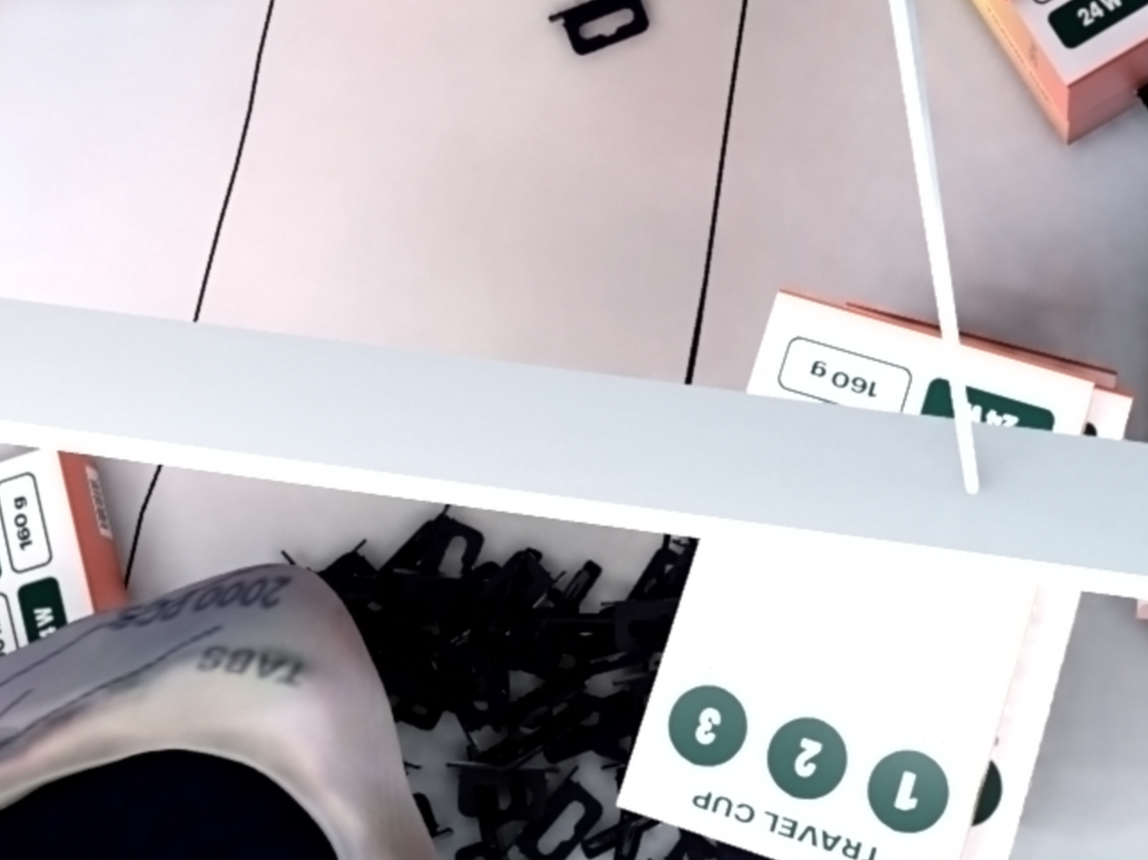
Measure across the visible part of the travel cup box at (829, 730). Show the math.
Physical size ≈ 11.7 cm
Edge pixels: (656, 681), (985, 775)
Size in pixels = √((985 - 656)² + (775 - 681)²) = 342 px
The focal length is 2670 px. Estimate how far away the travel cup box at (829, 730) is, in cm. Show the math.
Depth = focal length · physical size / size in pixels = 2670 · 11.7 / 342 = 91.3 cm
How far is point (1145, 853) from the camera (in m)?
1.207
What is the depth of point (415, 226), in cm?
133.8
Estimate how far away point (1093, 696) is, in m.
1.229
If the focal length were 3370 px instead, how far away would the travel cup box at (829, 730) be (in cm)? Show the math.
Depth = focal length · physical size / size in pixels = 3370 · 11.7 / 342 = 115.3 cm
